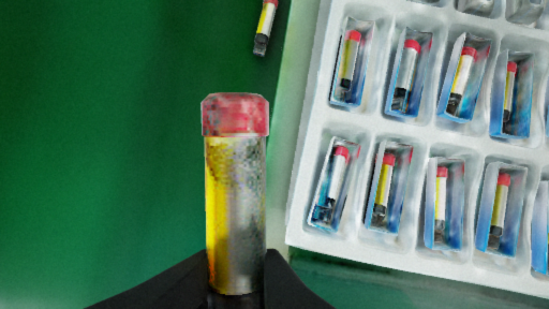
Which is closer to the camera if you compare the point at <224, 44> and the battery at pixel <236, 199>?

The battery at pixel <236, 199>

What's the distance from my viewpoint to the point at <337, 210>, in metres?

About 0.294 metres

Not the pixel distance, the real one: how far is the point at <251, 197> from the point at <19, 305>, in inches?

About 15.8 inches

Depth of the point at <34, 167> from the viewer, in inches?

About 14.2 inches

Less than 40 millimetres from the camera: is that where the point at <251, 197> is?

No

